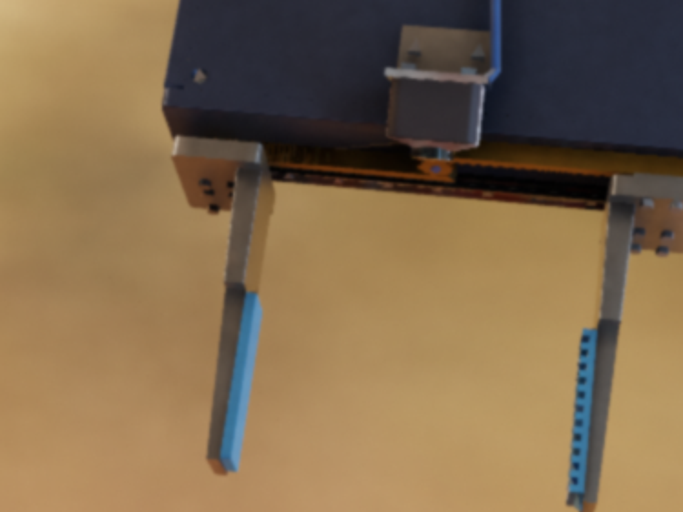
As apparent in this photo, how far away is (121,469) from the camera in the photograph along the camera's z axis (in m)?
0.646

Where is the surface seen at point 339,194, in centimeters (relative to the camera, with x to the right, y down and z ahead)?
(-0.1, -2.9, 79.3)

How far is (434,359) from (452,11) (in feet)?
0.786

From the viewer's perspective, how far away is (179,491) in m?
0.635

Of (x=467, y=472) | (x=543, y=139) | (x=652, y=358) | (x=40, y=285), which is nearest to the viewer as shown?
(x=543, y=139)

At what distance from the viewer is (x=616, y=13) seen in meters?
0.479

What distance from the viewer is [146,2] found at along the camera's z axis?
3.125 feet

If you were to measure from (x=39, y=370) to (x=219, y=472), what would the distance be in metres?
0.249

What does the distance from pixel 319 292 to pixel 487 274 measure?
0.075 m

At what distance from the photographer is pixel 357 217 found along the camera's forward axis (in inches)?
30.58

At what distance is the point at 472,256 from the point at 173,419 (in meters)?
0.165

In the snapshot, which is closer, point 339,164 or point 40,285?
point 339,164

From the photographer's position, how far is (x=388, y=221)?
0.774 metres

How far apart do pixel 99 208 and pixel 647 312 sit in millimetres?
261

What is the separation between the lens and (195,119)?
483 millimetres

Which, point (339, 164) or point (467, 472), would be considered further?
point (467, 472)

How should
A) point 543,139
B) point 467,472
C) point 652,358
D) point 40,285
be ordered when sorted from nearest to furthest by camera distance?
1. point 543,139
2. point 467,472
3. point 652,358
4. point 40,285

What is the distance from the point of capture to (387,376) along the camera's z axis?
2.250 feet

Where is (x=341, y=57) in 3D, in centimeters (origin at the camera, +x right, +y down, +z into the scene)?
(0.0, -5.7, 47.9)

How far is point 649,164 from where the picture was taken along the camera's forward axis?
0.465 metres

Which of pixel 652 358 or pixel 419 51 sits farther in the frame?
pixel 652 358

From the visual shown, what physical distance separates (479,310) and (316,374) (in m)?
0.081

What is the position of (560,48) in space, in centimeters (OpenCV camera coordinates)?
(6.2, -5.9, 47.6)
